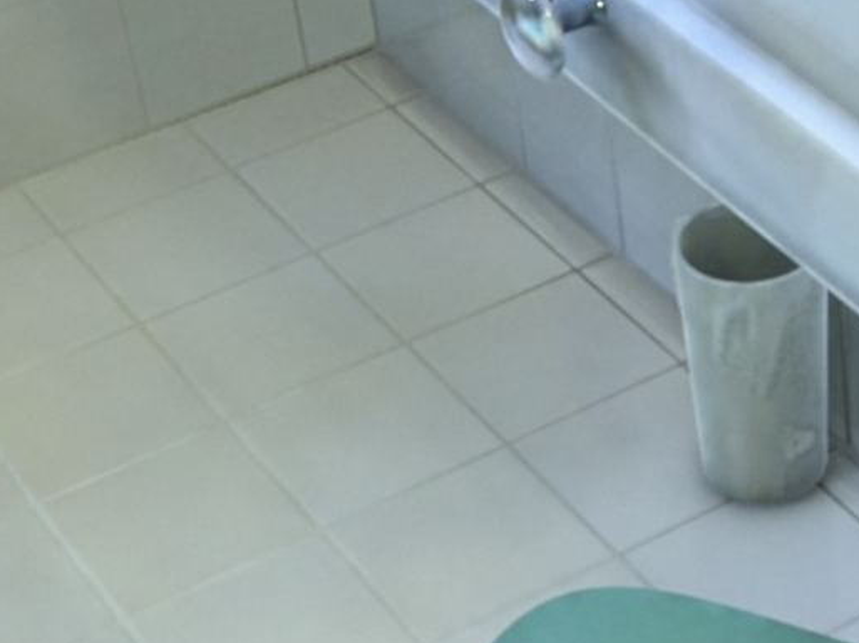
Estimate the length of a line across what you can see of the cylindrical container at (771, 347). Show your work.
Actual size ≈ 7.1 cm
Edge pixels: (688, 361), (826, 339)
Apparent size = √((826 − 688)² + (361 − 339)²) = 140 px
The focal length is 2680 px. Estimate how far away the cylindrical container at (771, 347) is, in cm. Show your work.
Depth = focal length × actual size ÷ apparent size = 2680 × 7.1 ÷ 140 = 135.9 cm
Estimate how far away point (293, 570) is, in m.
1.369
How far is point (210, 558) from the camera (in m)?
1.378
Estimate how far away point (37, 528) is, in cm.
140.2
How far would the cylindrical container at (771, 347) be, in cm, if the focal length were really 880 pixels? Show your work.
Depth = focal length × actual size ÷ apparent size = 880 × 7.1 ÷ 140 = 44.6 cm
